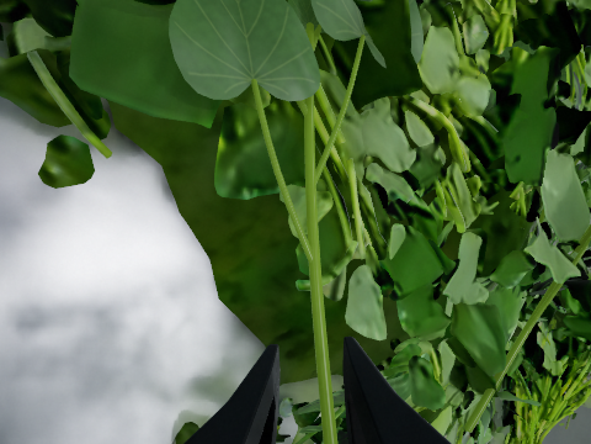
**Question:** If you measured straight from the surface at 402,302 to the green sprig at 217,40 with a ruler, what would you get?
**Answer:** 16.8 cm

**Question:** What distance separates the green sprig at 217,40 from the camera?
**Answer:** 12.6 cm

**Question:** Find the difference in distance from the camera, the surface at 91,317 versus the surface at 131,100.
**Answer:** 9.2 cm

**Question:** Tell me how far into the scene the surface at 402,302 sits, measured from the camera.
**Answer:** 19.9 cm

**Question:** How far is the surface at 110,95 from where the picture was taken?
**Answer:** 12.2 cm

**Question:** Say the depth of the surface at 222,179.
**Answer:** 15.6 cm

